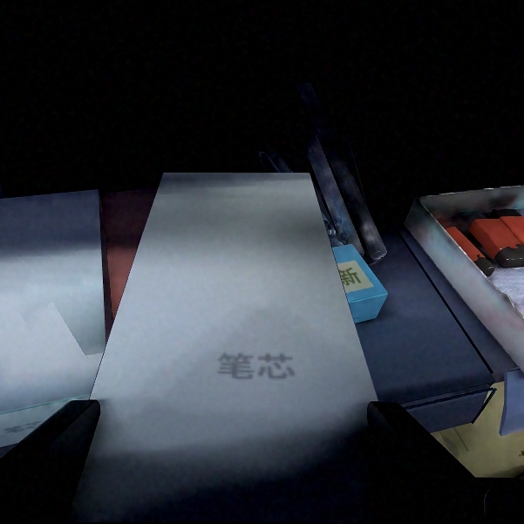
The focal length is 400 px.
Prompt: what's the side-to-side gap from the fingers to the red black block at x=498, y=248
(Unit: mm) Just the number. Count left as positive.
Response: -182

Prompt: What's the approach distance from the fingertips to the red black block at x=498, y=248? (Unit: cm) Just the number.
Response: 18.6

